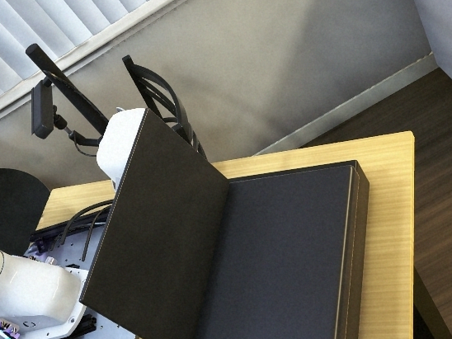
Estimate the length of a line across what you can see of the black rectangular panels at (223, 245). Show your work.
Actual size ≈ 37.0 cm
Edge pixels: (108, 213), (350, 281)
Size in pixels = √((350 - 108)² + (281 - 213)²) = 251 px
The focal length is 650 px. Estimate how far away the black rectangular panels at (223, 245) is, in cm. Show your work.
Depth = focal length · actual size / size in pixels = 650 · 37.0 / 251 = 95.8 cm
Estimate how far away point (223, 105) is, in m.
2.479
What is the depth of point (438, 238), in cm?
217.9
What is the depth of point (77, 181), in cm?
252.8
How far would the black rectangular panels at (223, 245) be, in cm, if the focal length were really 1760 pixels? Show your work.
Depth = focal length · actual size / size in pixels = 1760 · 37.0 / 251 = 259.4 cm
